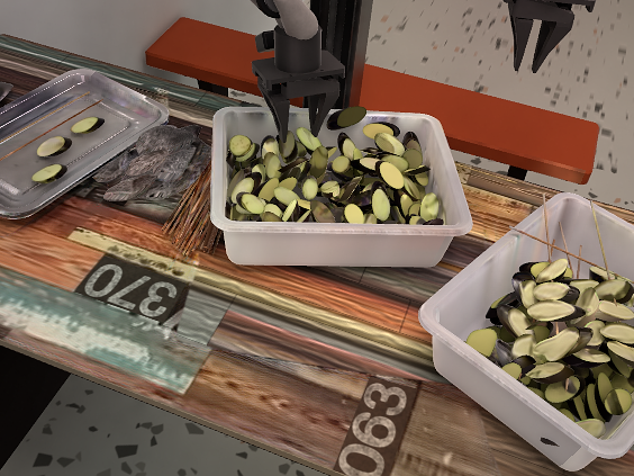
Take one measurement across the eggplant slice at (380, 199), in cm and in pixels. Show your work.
Real size ≈ 4.9 cm
Edges: (380, 182), (380, 219)
Apparent size = 219 − 182 = 37 px
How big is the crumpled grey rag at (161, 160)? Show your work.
Real size ≈ 14.8 cm
Edges: (107, 188), (202, 141)
Apparent size = √((202 − 107)² + (188 − 141)²) = 106 px
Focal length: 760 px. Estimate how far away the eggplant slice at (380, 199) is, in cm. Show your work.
Depth = focal length × real size / apparent size = 760 × 4.9 / 37 = 100.6 cm
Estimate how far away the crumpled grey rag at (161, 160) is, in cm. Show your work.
Depth = focal length × real size / apparent size = 760 × 14.8 / 106 = 106.1 cm
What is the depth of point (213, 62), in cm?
183.7
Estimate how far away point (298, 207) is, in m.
0.957
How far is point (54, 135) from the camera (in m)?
1.122
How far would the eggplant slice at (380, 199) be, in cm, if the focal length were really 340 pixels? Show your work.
Depth = focal length × real size / apparent size = 340 × 4.9 / 37 = 45.0 cm
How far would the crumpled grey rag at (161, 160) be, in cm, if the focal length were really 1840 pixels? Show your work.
Depth = focal length × real size / apparent size = 1840 × 14.8 / 106 = 256.9 cm
